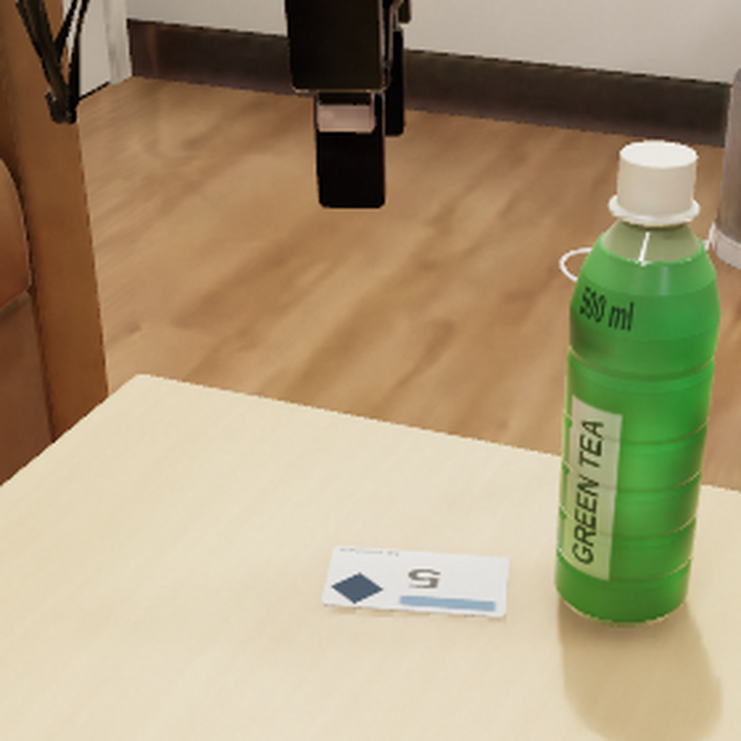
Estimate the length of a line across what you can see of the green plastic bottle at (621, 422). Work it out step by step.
Actual size: about 6.0 cm
Opposite edges: (564, 418), (706, 429)
Apparent size = sqrt((706 - 564)^2 + (429 - 418)^2) = 142 px
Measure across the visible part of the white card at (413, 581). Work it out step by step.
Actual size: about 8.5 cm
Opposite edges: (327, 575), (505, 588)
Apparent size = sqrt((505 - 327)^2 + (588 - 575)^2) = 178 px
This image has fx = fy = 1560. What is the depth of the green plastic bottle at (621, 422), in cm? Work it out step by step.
Distance = focal length * actual size / apparent size = 1560 * 6.0 / 142 = 65.9 cm
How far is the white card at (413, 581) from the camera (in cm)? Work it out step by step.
Distance = focal length * actual size / apparent size = 1560 * 8.5 / 178 = 74.5 cm
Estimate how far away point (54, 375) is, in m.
1.40
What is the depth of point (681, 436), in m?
0.65
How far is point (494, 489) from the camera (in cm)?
81.1
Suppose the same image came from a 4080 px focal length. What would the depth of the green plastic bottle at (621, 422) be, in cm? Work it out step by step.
Distance = focal length * actual size / apparent size = 4080 * 6.0 / 142 = 172.4 cm
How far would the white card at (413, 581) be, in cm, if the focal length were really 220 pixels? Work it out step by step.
Distance = focal length * actual size / apparent size = 220 * 8.5 / 178 = 10.5 cm
